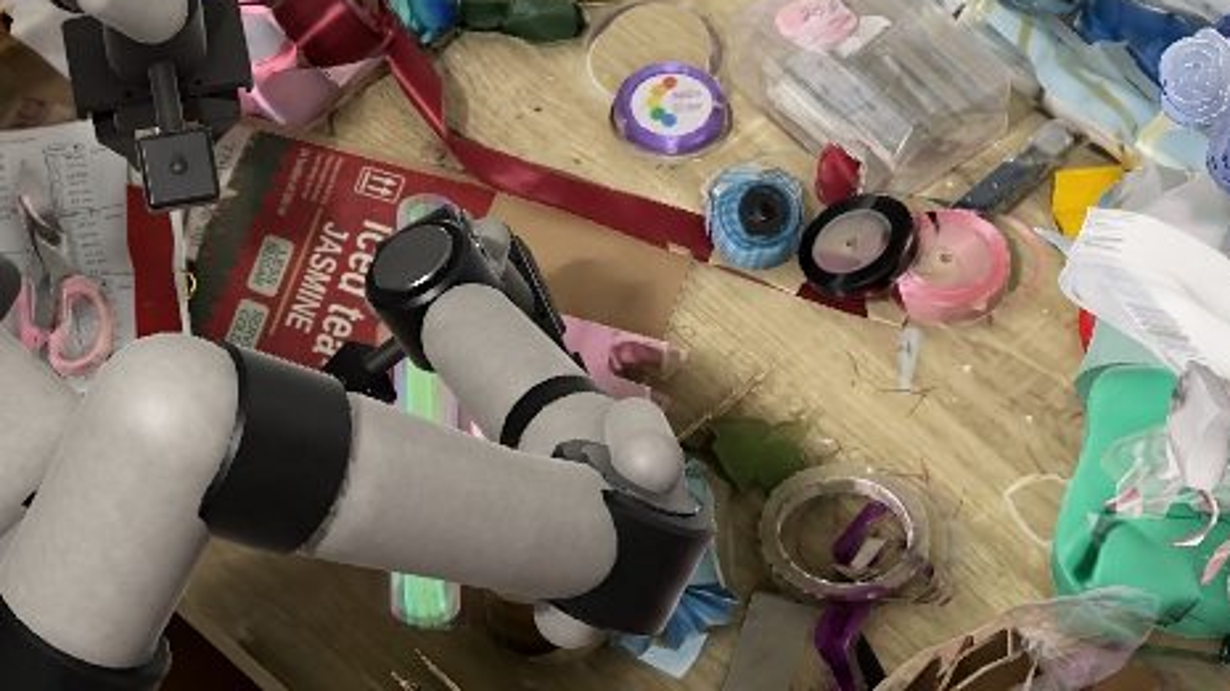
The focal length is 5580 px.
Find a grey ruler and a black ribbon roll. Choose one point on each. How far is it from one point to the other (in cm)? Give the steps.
Grey ruler: pixel (773, 639), depth ~ 312.4 cm
Black ribbon roll: pixel (853, 260), depth ~ 327.3 cm
Gap in the image plane ~ 21.3 cm
Depth gap = 327.3 - 312.4 = 14.9 cm
Total distance = sqrt(gap in the image plane**2 + depth gap**2) = sqrt(21.3**2 + 14.9**2) = 26.0 cm
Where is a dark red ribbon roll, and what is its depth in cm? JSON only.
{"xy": [318, 22], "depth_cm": 335.5}
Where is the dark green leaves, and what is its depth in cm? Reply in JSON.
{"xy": [501, 11], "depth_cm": 342.8}
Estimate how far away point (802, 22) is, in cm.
336.0
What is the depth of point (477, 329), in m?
2.885
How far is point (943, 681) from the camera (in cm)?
298.5
